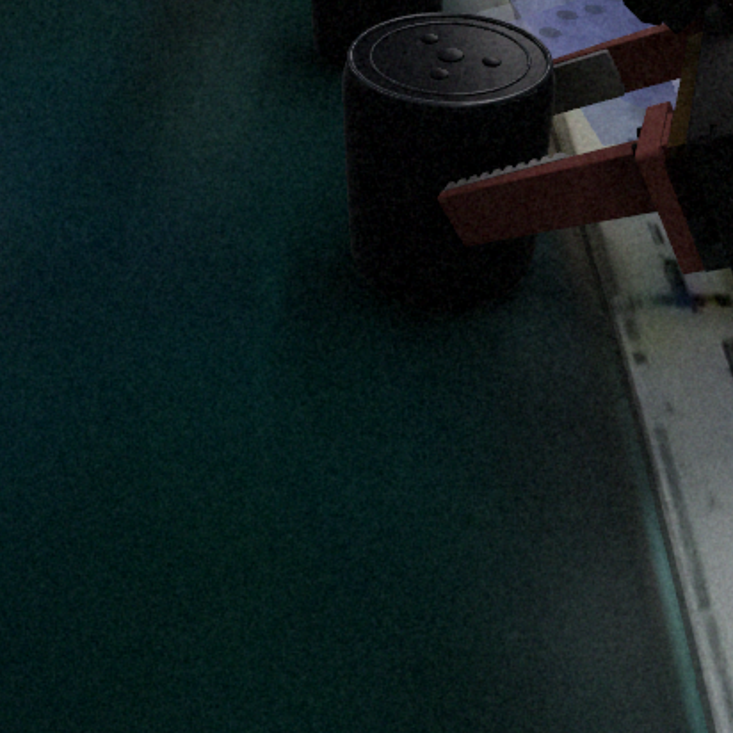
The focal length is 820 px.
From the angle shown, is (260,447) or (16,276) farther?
(16,276)

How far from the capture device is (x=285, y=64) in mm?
419

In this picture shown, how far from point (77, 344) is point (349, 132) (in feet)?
0.407

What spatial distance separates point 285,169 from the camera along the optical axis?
353mm

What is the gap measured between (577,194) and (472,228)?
0.037 m

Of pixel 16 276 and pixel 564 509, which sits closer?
pixel 564 509

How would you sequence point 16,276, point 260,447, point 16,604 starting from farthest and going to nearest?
point 16,276
point 260,447
point 16,604

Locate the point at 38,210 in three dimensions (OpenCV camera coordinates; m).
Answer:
(-0.147, -0.066, 0.343)

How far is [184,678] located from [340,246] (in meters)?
0.175

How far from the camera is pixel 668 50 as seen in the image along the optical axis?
0.831 ft

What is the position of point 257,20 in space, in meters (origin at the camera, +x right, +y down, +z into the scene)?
(-0.069, -0.204, 0.460)

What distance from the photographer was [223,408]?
0.875 feet

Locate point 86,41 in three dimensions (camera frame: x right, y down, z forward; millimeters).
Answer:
(-174, -192, 455)

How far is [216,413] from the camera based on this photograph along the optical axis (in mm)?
265

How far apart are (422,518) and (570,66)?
0.163 meters

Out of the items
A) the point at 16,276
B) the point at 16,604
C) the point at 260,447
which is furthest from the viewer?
the point at 16,276

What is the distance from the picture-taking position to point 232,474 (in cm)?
24.9

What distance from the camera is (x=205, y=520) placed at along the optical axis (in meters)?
0.239

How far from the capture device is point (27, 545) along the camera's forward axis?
0.767 feet

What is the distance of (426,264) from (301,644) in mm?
129

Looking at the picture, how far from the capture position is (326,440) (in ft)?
0.842

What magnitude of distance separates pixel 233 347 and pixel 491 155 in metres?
0.110
